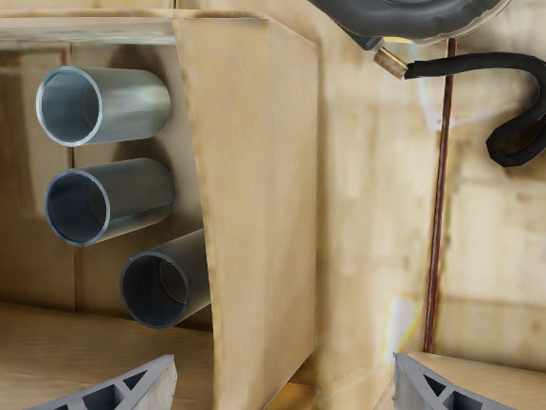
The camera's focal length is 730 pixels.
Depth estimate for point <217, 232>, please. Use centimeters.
18 centimetres

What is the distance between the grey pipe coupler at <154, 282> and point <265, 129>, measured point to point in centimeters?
9 centimetres

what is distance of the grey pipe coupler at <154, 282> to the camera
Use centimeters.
28 centimetres

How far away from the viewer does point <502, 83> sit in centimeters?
25 centimetres

